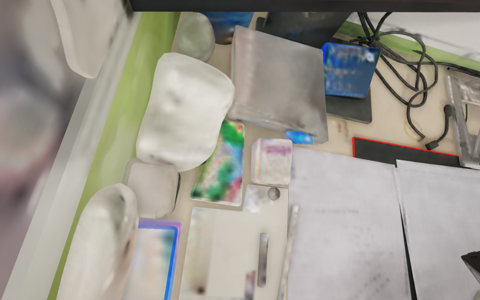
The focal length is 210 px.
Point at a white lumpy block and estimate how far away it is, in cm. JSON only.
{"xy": [185, 108], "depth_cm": 21.8}
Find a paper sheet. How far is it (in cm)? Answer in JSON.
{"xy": [453, 171], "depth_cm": 40.3}
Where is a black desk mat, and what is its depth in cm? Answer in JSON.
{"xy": [360, 147], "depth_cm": 37.5}
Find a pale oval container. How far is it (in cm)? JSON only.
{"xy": [191, 37], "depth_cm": 28.0}
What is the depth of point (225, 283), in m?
0.276
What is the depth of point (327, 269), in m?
0.311
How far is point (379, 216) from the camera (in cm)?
34.8
